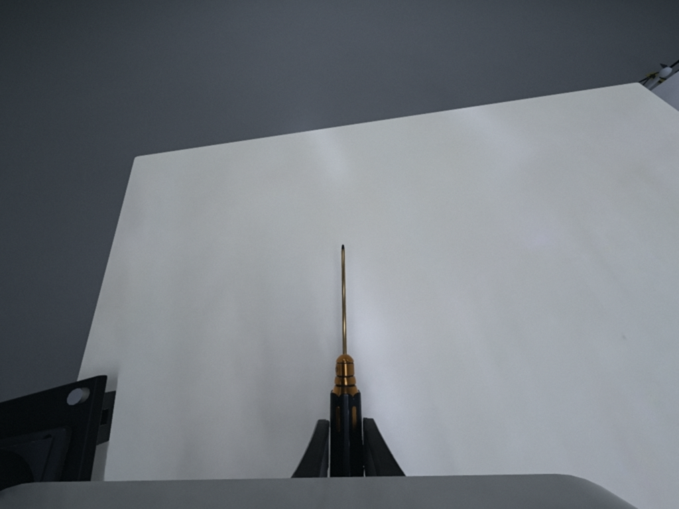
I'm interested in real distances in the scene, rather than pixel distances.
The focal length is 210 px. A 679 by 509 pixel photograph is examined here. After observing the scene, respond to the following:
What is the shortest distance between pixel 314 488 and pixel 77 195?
1.887 m

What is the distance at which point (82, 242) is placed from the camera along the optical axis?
3.470 feet

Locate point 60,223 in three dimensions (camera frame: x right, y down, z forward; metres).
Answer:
(-1.449, -0.163, 1.107)

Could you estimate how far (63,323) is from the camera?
0.899 metres

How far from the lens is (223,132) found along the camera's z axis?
1388 mm

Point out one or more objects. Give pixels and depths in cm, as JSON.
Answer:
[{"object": "black screwdriver", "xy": [343, 411], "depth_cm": 11.7}]

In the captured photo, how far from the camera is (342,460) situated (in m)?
0.109

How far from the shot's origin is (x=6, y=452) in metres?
0.120

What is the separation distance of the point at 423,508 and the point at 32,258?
1.789 m

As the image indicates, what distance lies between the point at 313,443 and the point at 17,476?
0.526ft

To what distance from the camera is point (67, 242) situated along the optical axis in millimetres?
1060

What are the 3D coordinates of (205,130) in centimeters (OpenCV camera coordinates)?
(-87.6, -81.5, 140.0)

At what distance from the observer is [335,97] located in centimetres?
154.0

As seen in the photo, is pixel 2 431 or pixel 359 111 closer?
pixel 2 431

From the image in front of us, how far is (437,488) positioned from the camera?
23mm

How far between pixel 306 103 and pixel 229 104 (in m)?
0.545

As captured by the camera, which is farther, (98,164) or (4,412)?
(98,164)

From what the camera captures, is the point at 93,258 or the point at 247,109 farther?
the point at 247,109
